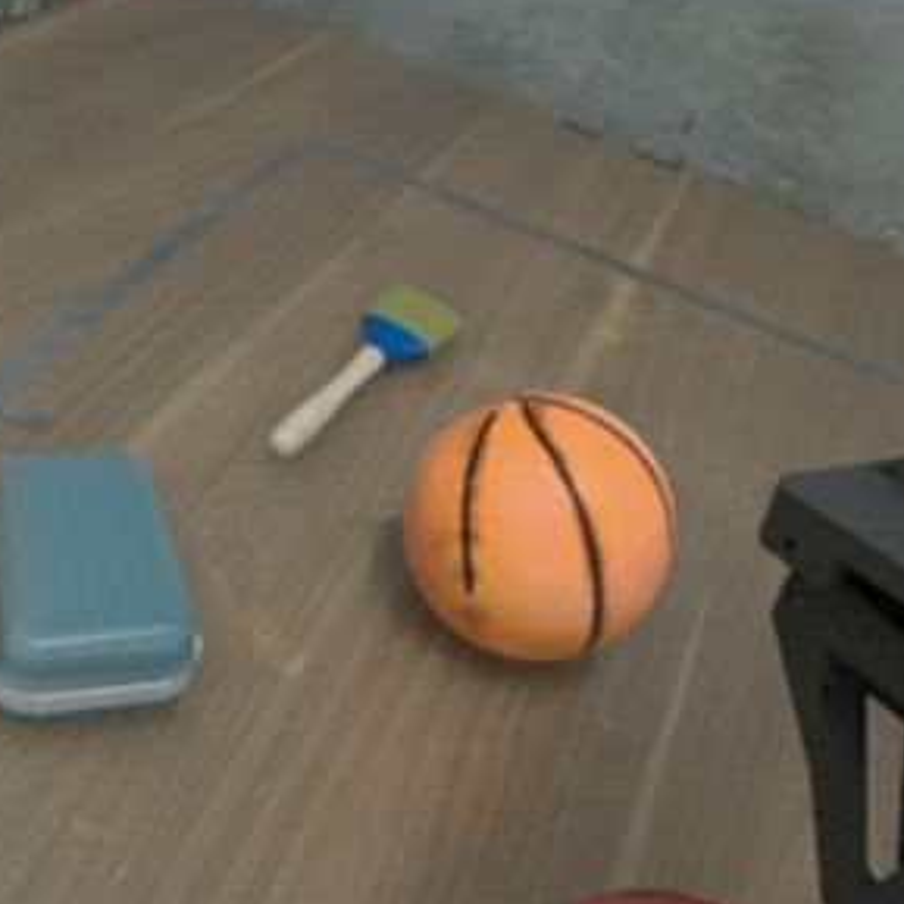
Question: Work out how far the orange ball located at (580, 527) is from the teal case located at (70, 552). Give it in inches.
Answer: Looks like 7.9 inches.

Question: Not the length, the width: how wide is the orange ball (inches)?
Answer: Something like 4.4 inches.

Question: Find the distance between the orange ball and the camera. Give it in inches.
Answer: Depth: 19.1 inches.

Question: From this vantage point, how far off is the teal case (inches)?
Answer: Estimated at 18.8 inches.

